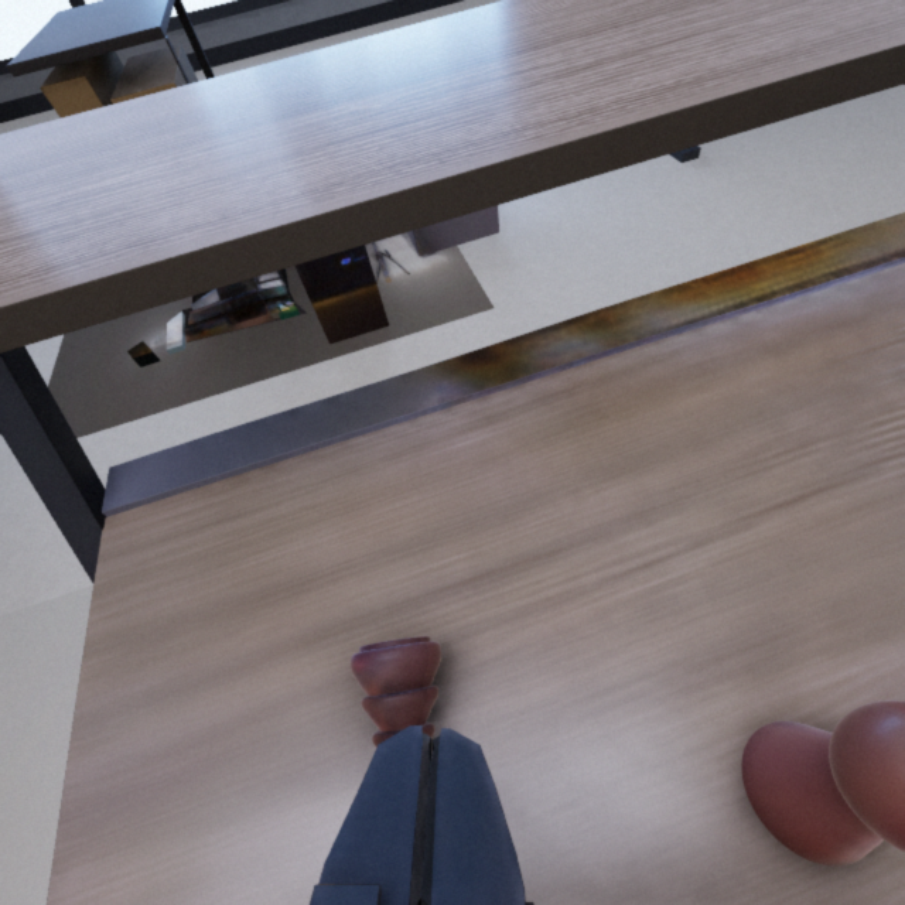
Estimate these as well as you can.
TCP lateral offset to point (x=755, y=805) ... Right by 10.2cm
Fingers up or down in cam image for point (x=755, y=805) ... Down
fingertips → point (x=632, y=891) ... 9.2cm
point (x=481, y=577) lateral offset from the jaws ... Right by 1.8cm
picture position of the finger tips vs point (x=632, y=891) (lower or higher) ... Higher
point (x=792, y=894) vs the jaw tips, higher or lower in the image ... Lower
